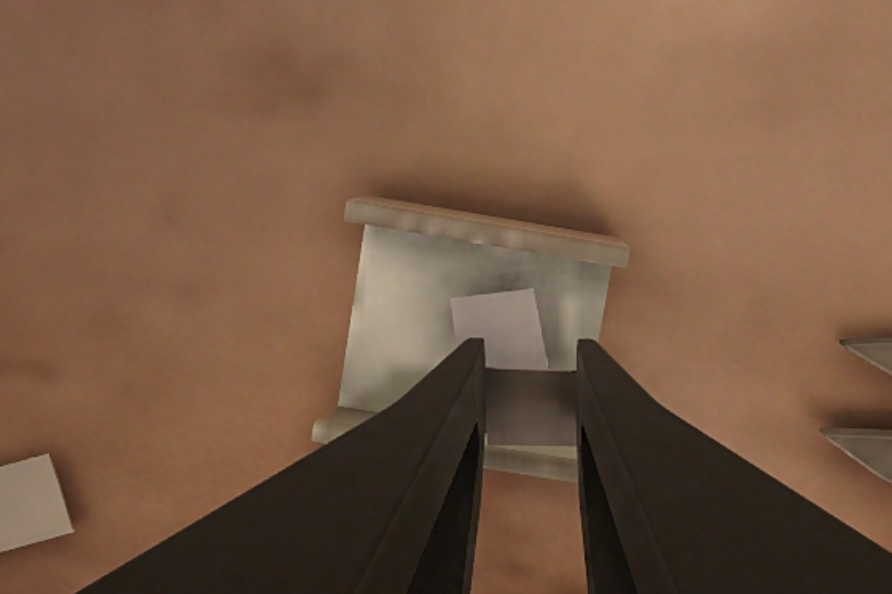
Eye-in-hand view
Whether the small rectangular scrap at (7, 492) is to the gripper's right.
No.
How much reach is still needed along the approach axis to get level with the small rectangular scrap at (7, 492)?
1.7 centimetres.
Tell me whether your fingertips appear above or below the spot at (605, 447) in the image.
Above.
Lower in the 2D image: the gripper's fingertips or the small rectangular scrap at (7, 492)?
The small rectangular scrap at (7, 492).
